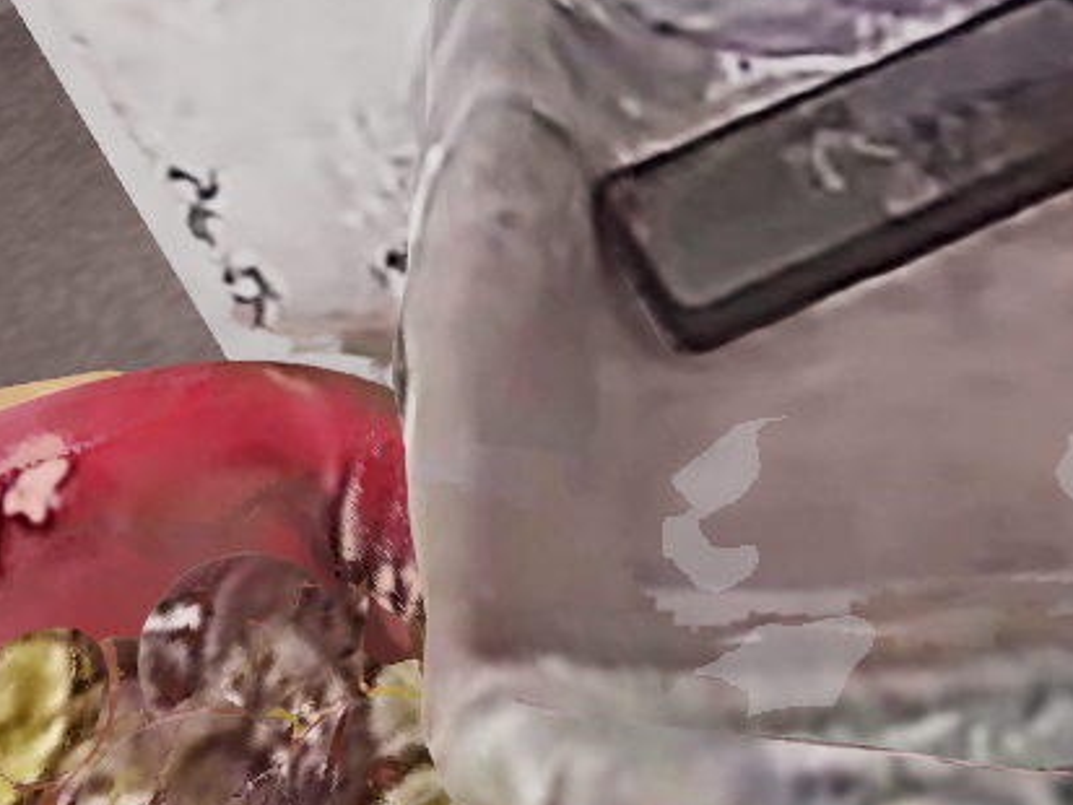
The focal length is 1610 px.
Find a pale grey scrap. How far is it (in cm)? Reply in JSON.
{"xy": [827, 660], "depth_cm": 34.2}
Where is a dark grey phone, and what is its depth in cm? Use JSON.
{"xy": [931, 141], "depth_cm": 45.2}
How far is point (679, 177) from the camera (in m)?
0.47
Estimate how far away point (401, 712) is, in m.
0.47
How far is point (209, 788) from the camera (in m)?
0.47
